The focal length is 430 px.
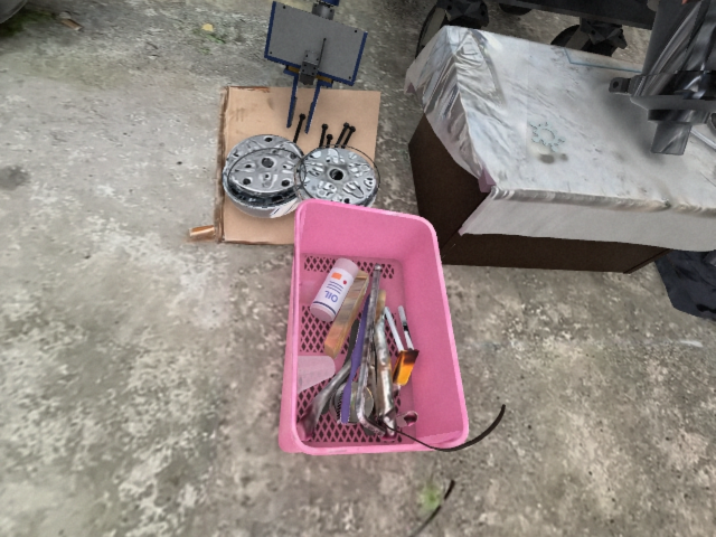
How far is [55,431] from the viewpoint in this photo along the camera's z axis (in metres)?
0.503

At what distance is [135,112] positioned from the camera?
727 millimetres

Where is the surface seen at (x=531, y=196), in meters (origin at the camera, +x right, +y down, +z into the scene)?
(0.214, -0.089, 0.524)

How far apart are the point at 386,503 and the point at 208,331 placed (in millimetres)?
331

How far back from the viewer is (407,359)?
61.1cm

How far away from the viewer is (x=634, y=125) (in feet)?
2.092

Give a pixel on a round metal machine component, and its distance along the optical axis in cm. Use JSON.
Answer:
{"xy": [288, 207], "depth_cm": 65.8}

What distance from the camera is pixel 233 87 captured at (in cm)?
79.8

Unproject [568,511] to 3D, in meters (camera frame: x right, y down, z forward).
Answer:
(0.300, 0.346, 0.607)

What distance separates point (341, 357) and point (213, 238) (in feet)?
0.882

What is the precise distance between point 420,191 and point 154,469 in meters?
0.584

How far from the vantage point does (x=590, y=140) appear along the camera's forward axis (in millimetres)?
596

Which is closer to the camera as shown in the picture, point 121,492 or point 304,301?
point 121,492

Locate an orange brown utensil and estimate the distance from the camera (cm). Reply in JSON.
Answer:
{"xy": [405, 366], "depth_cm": 61.0}

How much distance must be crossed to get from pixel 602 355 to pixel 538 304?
0.136 m

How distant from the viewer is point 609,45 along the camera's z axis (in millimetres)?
856

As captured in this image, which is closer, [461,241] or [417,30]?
[461,241]

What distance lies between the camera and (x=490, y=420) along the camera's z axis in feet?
2.096

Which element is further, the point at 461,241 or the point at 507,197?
the point at 461,241
